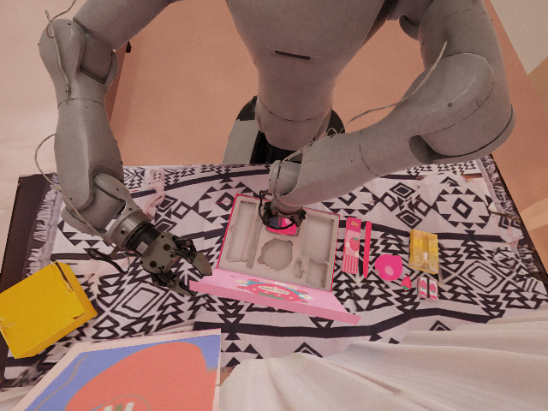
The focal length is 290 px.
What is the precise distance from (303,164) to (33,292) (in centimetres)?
74.6

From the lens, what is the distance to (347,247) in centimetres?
86.9

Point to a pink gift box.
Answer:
(238, 271)

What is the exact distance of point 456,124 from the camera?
1.108 ft

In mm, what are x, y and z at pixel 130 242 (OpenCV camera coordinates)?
(-255, 66, 515)

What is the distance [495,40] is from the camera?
36.9 centimetres

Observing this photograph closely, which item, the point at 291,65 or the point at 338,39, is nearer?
the point at 338,39

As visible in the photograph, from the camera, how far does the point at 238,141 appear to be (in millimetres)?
1437

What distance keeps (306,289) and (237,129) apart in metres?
0.99

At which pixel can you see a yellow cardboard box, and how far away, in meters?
[44,299], 0.722 meters

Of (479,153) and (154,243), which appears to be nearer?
(479,153)

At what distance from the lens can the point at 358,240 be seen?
88.1 cm

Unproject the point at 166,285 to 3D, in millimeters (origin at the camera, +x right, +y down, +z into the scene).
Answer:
(-199, 148, 535)

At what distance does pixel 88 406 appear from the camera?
20.30 inches

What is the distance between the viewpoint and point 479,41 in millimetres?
363

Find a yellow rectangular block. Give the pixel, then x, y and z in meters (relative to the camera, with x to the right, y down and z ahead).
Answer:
[421, 245], at (0.450, 0.121, 0.881)

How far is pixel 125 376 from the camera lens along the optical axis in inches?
23.43

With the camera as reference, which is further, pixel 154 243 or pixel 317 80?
pixel 317 80

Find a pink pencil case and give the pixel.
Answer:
(353, 229)

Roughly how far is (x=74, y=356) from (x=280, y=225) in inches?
23.23

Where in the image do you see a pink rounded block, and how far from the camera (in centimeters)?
(388, 266), 84.6 centimeters

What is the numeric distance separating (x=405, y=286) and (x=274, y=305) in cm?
49.5
